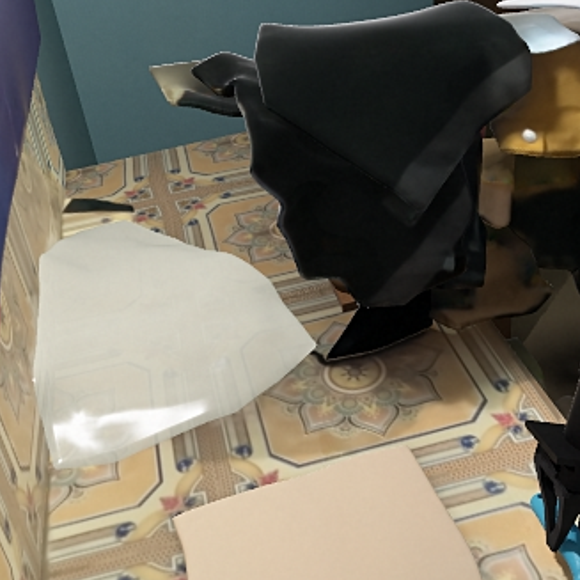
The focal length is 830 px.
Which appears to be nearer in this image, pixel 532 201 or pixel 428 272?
pixel 428 272

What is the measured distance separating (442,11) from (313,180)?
268 mm

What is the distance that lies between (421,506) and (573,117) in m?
0.427

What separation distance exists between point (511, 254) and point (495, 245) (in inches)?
0.92

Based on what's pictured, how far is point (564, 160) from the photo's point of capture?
96.7 cm

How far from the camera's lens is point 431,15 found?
922mm

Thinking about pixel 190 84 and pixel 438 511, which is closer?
pixel 438 511

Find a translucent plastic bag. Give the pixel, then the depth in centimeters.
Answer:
(142,325), 109.4 centimeters

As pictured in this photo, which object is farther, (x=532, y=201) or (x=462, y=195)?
(x=532, y=201)

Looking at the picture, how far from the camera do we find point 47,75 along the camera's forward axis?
188.4cm

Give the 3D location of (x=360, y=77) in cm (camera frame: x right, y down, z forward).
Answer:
(7.4, -22.1, 85.5)

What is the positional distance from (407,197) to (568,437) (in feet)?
0.888

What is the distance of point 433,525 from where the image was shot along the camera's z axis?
0.818m

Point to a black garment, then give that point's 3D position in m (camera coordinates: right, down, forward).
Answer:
[371,109], at (0.083, -0.184, 0.839)

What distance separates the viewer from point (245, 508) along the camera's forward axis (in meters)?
0.866

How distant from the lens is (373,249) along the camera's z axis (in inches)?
33.63

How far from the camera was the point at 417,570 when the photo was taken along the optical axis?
77.9 centimetres

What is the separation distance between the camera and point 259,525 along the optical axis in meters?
0.845

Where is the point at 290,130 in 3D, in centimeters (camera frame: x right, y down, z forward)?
(0.0, -16.4, 85.0)
